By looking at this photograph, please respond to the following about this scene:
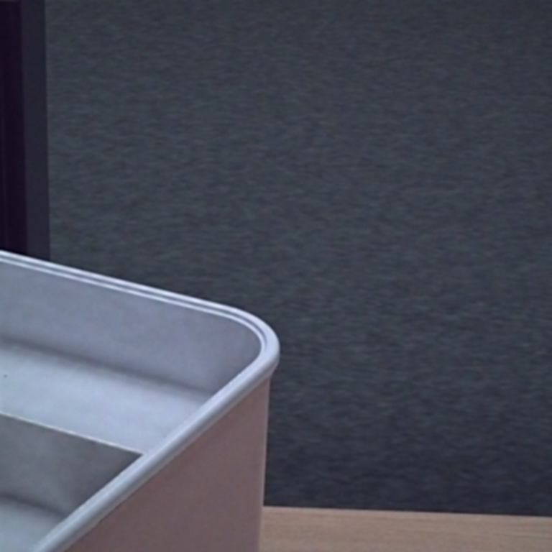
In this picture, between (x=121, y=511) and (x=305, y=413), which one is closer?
(x=121, y=511)

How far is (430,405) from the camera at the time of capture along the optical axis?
2.08m

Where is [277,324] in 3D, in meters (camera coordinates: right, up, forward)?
(0.001, -0.056, 2.255)

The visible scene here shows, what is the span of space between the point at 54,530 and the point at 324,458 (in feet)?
5.11

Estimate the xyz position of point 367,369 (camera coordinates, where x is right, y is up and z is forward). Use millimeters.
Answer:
(102, -103, 2157)

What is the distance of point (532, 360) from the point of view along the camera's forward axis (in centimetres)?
218.8

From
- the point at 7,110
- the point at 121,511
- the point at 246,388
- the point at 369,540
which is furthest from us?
the point at 7,110

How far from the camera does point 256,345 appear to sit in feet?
1.70

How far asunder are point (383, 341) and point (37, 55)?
1.20 metres

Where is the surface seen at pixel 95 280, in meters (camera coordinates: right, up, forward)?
(-0.051, -0.001, 0.544)

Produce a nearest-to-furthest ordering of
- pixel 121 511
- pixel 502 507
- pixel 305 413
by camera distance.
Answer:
1. pixel 121 511
2. pixel 502 507
3. pixel 305 413

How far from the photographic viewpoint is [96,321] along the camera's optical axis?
546 mm

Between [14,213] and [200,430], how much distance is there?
0.58 m

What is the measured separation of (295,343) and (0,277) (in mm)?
1659

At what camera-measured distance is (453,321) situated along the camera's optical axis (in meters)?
2.27

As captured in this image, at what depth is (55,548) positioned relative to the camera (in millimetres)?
419

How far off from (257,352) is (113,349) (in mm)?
50

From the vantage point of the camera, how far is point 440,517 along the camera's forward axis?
679 mm

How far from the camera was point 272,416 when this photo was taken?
2.05 metres

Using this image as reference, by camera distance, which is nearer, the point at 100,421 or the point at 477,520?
the point at 100,421

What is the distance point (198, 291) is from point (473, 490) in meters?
0.54

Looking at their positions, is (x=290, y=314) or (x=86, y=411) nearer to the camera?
(x=86, y=411)

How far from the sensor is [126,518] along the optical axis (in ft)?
1.48
